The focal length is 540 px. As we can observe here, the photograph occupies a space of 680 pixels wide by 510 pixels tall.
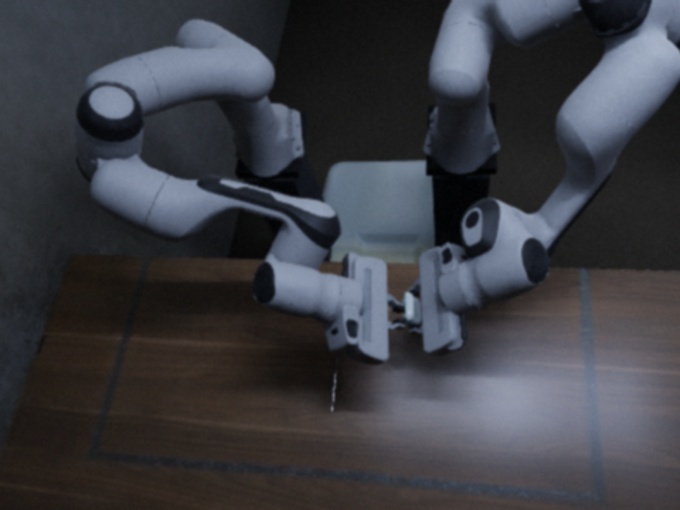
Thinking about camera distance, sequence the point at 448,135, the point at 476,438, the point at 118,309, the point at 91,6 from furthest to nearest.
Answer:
the point at 91,6
the point at 118,309
the point at 448,135
the point at 476,438

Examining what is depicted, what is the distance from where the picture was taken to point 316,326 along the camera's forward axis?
1.226 metres

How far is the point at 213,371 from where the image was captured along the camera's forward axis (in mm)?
1221

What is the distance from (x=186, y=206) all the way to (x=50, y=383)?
26.98 inches

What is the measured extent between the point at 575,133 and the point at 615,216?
1555 millimetres

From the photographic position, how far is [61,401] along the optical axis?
4.115 feet

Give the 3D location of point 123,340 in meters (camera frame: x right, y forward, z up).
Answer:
(-0.516, 1.297, -0.205)

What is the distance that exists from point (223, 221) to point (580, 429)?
1.678 m

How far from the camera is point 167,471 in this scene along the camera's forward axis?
1.140 meters

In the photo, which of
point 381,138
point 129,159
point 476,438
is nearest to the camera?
point 129,159

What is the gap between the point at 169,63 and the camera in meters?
1.024

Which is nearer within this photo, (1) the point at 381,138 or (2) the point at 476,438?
(2) the point at 476,438

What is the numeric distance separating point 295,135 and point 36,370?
0.866m

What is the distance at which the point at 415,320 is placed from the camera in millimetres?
1038

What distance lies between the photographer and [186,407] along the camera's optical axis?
3.921ft

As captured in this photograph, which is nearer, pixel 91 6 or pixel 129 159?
pixel 129 159

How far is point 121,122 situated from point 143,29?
1012 millimetres

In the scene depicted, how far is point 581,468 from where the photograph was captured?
1006mm

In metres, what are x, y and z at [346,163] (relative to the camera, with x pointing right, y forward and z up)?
(0.024, 2.049, 0.346)

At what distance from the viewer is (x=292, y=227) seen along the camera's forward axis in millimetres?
932

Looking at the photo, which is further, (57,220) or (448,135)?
(57,220)

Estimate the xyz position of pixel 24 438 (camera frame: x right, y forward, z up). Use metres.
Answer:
(-0.713, 1.230, -0.415)

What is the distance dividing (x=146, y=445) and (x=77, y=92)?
3.031 ft
